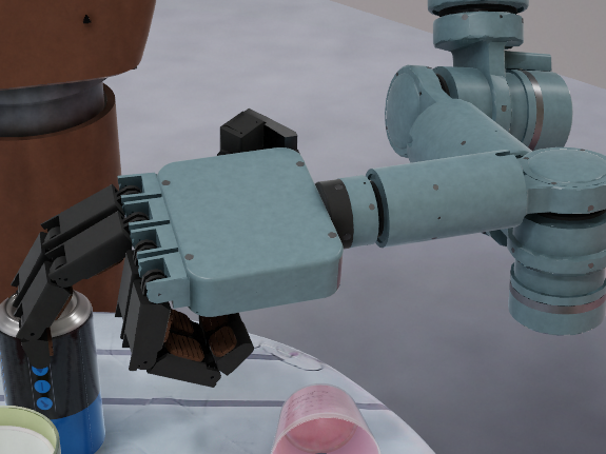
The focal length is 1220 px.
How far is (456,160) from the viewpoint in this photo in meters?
0.73

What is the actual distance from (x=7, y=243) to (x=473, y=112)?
1.416ft

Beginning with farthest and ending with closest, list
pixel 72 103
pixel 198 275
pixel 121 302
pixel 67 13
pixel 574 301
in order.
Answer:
pixel 72 103
pixel 67 13
pixel 574 301
pixel 121 302
pixel 198 275

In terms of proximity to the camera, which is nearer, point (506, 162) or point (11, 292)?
point (506, 162)

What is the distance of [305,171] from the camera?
732mm

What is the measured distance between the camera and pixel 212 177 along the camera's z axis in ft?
2.37

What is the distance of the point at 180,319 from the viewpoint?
730mm

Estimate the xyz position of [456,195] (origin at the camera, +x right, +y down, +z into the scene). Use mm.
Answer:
(90, -19, 718)

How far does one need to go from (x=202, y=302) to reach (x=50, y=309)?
0.10m

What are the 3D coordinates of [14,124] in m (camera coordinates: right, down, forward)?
(-0.242, -0.086, 1.019)

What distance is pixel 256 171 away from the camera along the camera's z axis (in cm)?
73.0

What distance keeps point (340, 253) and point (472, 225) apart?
96 mm

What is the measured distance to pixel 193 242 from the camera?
0.68m

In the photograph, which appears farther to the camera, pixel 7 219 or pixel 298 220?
pixel 7 219

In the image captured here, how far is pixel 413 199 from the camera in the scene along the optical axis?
0.71 meters

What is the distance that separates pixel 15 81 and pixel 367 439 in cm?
40.4

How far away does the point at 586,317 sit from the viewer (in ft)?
2.54
